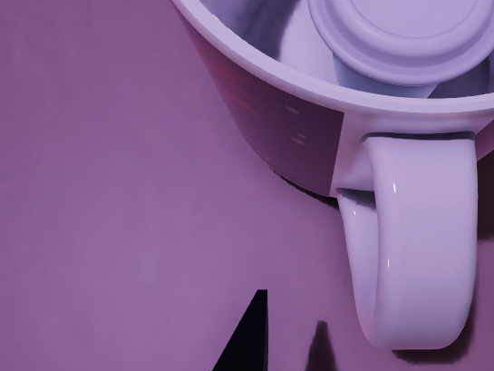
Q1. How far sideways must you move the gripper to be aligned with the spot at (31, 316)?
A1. 7.3 centimetres to the left

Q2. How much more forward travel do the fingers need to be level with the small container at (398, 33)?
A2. 3.6 centimetres

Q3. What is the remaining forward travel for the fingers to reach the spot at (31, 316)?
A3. 2.6 centimetres

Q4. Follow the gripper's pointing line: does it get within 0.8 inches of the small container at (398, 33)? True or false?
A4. false

